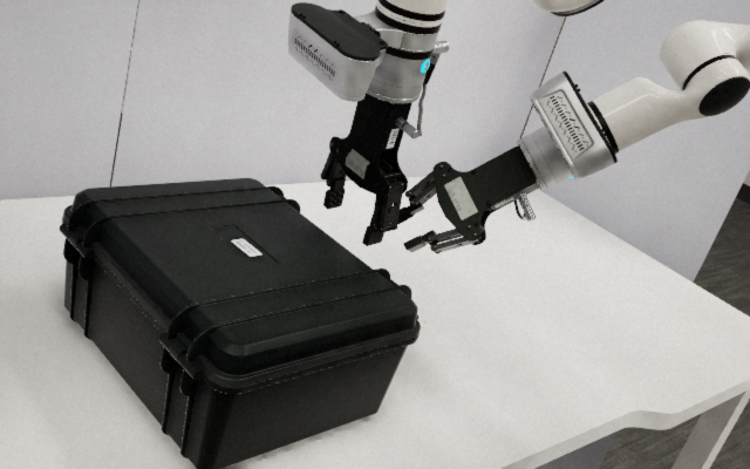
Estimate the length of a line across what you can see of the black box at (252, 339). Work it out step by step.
Actual size ≈ 31.4 cm
Edge pixels: (72, 202), (358, 419)
Size in pixels = √((358 - 72)² + (419 - 202)²) = 359 px
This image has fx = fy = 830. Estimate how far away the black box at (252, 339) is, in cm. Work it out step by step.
Depth = focal length × actual size / size in pixels = 830 × 31.4 / 359 = 72.6 cm
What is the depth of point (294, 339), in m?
0.632
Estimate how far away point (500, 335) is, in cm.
99.4
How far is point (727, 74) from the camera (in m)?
0.764
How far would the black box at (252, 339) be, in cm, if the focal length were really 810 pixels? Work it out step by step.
Depth = focal length × actual size / size in pixels = 810 × 31.4 / 359 = 70.8 cm
